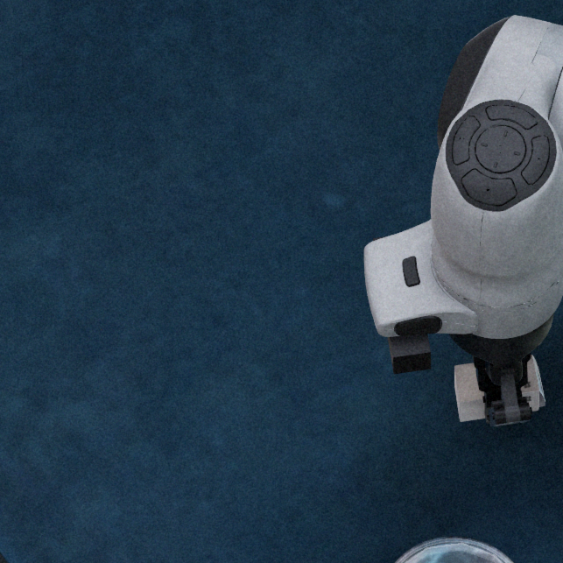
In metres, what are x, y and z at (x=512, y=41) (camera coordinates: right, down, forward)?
(0.148, -0.153, 2.272)

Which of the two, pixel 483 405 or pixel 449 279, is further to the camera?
pixel 483 405

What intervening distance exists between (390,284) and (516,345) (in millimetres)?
99

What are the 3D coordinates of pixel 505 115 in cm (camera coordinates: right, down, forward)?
(13.9, -10.3, 220.8)

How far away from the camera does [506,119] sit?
2.207m

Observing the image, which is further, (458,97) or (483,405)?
(483,405)

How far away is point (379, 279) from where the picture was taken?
2.333 meters

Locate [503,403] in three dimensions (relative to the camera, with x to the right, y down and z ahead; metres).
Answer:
(0.150, 0.082, 2.407)

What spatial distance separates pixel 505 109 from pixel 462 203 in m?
0.065

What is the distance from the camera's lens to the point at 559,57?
2.265m

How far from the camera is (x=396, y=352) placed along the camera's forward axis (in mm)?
2335

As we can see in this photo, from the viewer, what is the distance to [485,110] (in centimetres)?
221.5

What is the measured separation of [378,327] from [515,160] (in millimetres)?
185

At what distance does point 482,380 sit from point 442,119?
233 mm

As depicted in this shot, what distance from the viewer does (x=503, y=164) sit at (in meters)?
2.198

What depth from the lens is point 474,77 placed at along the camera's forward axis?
227.1 cm

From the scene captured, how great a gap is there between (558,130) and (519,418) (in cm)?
23.3

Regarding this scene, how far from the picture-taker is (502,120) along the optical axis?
2.207 meters

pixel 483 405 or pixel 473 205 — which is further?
pixel 483 405

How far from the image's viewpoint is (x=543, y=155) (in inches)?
86.51

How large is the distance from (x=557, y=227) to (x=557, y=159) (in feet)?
0.184
